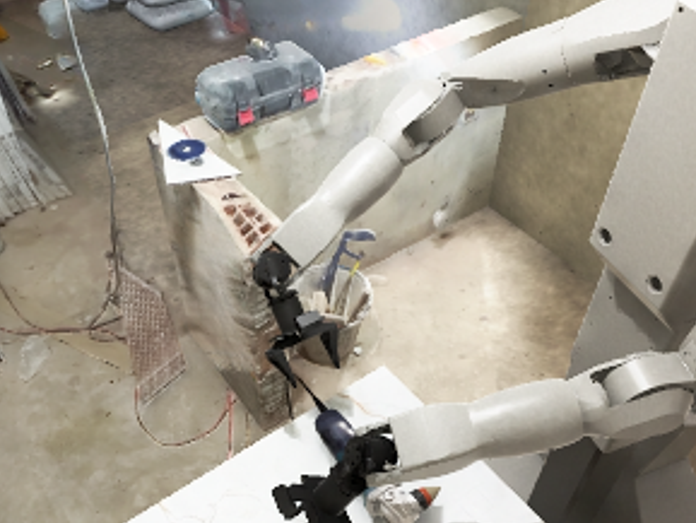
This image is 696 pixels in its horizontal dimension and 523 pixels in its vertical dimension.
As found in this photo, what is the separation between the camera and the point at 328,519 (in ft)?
3.600

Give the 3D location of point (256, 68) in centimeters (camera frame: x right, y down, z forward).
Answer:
(-27.3, -56.5, 208.7)

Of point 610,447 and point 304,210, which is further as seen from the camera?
point 610,447

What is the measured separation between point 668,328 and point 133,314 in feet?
6.776

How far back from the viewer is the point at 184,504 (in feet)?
4.063

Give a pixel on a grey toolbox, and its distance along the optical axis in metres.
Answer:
[232,85], 2.016 metres

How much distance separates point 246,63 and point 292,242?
0.996 metres

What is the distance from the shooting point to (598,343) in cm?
138.1

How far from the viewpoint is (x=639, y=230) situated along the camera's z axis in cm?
111.5

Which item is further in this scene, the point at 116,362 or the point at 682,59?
the point at 116,362

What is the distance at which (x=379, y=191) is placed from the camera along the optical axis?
1339mm

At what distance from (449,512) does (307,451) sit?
0.931 ft

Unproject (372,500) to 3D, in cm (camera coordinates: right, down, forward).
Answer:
(4.1, 41.1, 119.2)

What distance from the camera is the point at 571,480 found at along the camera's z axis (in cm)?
163.1

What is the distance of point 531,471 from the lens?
6.615 ft

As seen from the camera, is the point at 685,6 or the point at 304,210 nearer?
the point at 685,6

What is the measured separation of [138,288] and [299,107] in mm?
1133

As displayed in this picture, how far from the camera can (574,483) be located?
1624 millimetres
